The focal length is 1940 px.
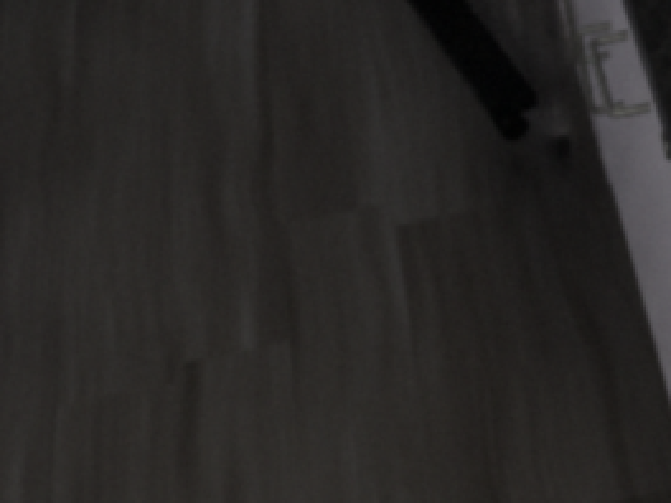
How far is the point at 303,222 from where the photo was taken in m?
2.611

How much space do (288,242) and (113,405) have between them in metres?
0.331

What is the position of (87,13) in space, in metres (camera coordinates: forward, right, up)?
(3.081, -0.391, 0.376)

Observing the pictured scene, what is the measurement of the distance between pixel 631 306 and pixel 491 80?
41.6cm

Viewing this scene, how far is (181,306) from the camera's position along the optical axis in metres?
2.545

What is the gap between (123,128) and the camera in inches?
112.07

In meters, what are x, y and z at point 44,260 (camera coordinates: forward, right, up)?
(2.671, -0.397, -0.012)

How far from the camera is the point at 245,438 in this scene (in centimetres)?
235.2

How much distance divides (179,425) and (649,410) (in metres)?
0.575

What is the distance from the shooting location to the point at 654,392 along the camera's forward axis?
2.261m

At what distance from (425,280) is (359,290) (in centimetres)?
8.6

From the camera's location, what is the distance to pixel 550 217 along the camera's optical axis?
98.96 inches

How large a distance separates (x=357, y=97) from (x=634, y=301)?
59.7 centimetres

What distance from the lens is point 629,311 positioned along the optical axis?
93.04 inches

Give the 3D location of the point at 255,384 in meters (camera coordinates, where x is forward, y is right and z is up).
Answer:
(2.412, -0.099, -0.165)

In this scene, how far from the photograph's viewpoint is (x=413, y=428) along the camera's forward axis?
7.559 ft

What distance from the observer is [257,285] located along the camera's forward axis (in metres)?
2.541
